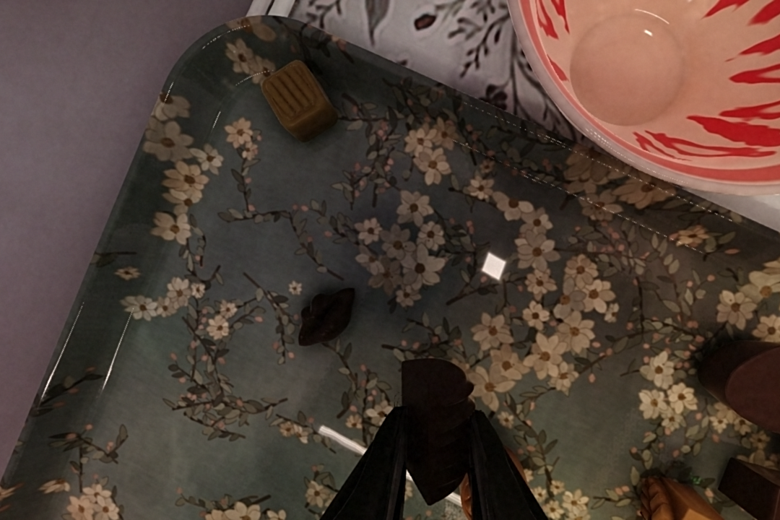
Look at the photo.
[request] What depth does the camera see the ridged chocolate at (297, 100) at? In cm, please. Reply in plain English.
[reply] Depth: 11.3 cm.
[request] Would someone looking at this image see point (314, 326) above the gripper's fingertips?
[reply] Yes.
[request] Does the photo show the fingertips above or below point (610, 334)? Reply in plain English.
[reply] In the photo, the fingertips are below point (610, 334).
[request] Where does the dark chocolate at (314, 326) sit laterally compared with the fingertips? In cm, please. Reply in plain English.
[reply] It comes to 5.4 cm to the left.
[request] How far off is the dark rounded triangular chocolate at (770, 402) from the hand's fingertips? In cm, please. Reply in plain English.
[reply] 12.3 cm away.
